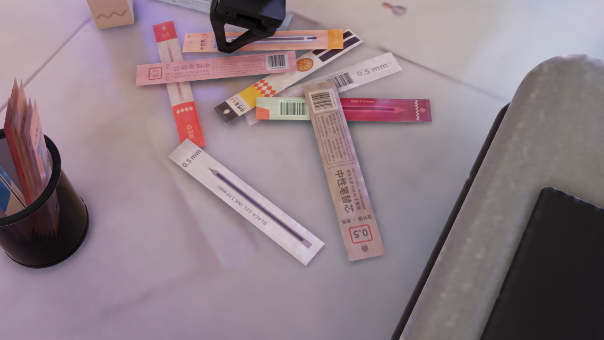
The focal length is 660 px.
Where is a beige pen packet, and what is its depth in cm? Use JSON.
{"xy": [360, 232], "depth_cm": 59.3}
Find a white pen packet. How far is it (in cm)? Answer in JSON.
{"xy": [211, 171], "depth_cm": 63.4}
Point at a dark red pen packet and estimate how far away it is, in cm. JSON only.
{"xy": [384, 113], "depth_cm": 66.0}
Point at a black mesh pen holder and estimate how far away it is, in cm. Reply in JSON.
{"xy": [63, 217], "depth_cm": 56.2}
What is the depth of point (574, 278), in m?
0.36
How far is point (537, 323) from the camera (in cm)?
35.0
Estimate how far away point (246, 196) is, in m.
0.62
